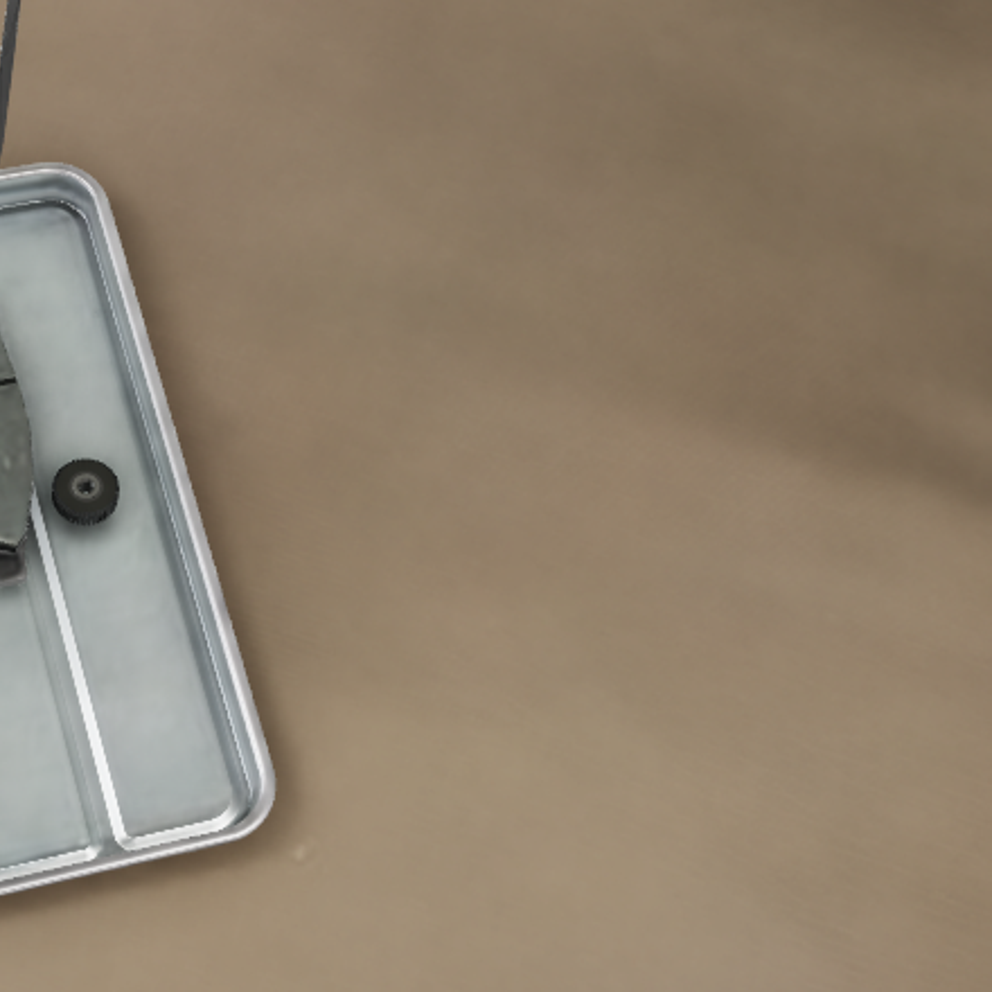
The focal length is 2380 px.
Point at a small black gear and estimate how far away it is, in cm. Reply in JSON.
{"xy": [71, 488], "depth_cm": 73.0}
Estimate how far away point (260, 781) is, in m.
0.69
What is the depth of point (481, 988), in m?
0.69
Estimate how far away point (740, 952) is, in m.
0.70
